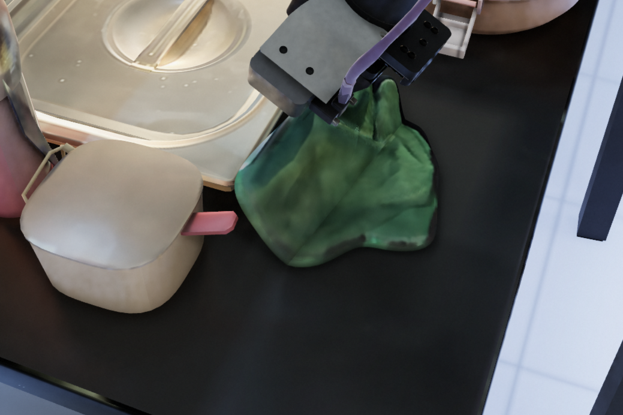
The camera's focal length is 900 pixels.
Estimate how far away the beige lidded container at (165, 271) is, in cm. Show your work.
Physical size ≈ 9.3 cm
Edge pixels: (49, 279), (189, 271)
Size in pixels = √((189 − 49)² + (279 − 271)²) = 140 px
Depth = focal length × physical size / size in pixels = 900 × 9.3 / 140 = 59.8 cm
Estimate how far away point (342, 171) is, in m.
0.69
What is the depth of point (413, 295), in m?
0.64
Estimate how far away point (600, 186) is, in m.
1.63
